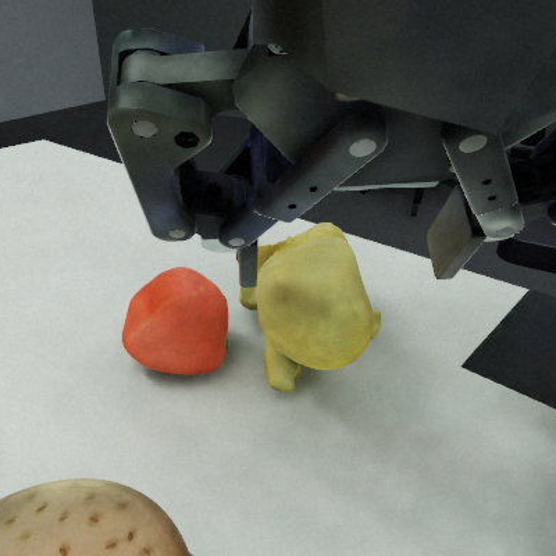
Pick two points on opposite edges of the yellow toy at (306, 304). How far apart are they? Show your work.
Actual size ≈ 4.6 cm
Edges: (261, 325), (361, 280)
Apparent size = √((361 − 261)² + (325 − 280)²) = 110 px
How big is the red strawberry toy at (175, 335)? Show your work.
Actual size ≈ 5.1 cm
Edges: (175, 268), (175, 373)
Apparent size = 373 − 268 = 105 px
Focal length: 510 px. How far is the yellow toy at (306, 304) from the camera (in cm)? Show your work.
Distance = focal length × actual size / apparent size = 510 × 4.6 / 110 = 21.3 cm
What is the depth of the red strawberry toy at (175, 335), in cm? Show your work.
Distance = focal length × actual size / apparent size = 510 × 5.1 / 105 = 24.8 cm
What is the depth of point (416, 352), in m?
0.27
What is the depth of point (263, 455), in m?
0.21
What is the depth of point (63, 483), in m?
0.12
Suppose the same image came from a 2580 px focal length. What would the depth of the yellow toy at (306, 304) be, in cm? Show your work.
Distance = focal length × actual size / apparent size = 2580 × 4.6 / 110 = 107.9 cm
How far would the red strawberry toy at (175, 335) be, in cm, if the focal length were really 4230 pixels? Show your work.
Distance = focal length × actual size / apparent size = 4230 × 5.1 / 105 = 205.5 cm
